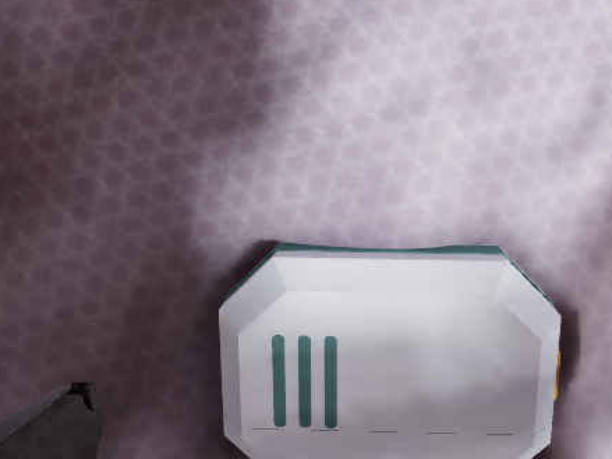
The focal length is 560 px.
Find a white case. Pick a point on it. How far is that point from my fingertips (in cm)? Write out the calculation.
Where the fingertips would meet: pixel (368, 403), depth ≈ 9.3 cm
White case: pixel (430, 341), depth ≈ 9.6 cm
Ahead = object depth - fingertip depth = 9.6 - 9.3 = 0.3 cm
Right of the fingertips ≈ 1.0 cm
Down from the fingertips ≈ -1.0 cm
Straight-line distance = sqrt(ahead^2 + right^2 + down^2) = sqrt(0.3^2 + 1.0^2 + (-1.0)^2) = 1.4 cm
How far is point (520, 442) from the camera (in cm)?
10.0
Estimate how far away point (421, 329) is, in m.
0.096
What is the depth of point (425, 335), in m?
0.096
